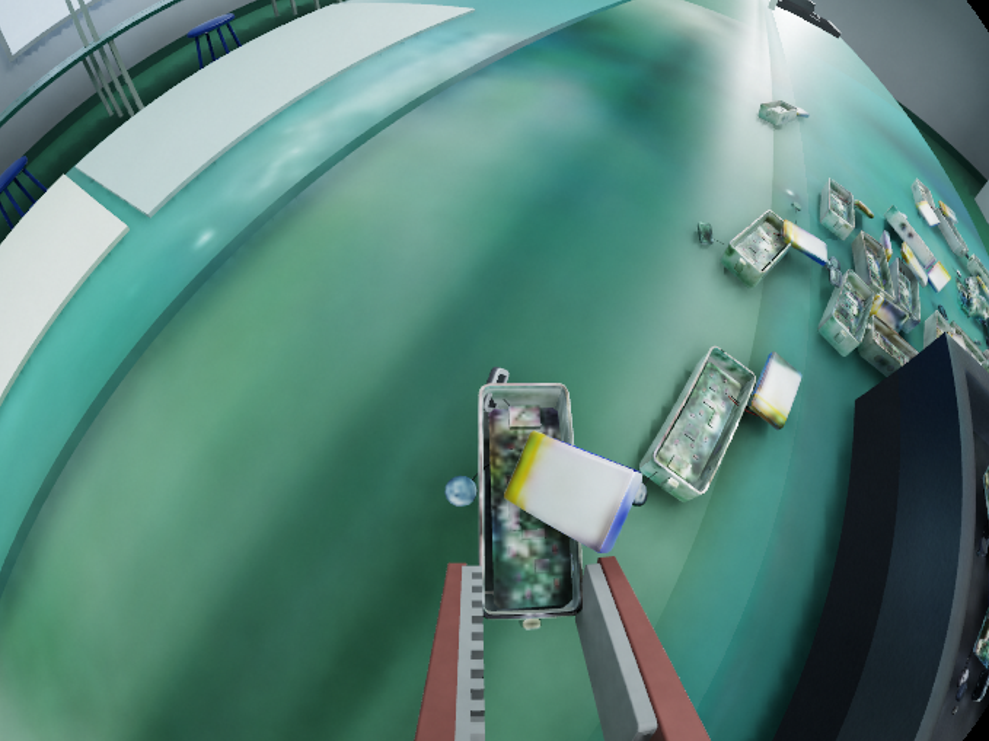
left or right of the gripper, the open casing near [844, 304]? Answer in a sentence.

In this image, the open casing near [844, 304] sits on the gripper's right.

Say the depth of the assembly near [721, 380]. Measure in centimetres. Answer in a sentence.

The assembly near [721, 380] lies at roughly 15.4 centimetres from the camera.

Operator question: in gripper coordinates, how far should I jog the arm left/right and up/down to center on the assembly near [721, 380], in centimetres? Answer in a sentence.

The in-plane displacement from the gripper axis to the assembly near [721, 380] amounts to 8.9 centimetres right and 2.5 centimetres up.

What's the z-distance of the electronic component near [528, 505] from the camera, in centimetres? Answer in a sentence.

Along the camera's viewing axis, the electronic component near [528, 505] is 8.9 centimetres out.

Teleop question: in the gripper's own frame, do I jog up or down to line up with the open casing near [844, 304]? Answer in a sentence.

To aim directly at the open casing near [844, 304], the end effector must shift, in its own frame, up.

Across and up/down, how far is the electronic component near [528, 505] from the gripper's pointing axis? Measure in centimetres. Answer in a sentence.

In the gripper's frame, pointing the fingers straight at the electronic component near [528, 505] calls for a shift of 0.1 centimetres left and 1.7 centimetres up.

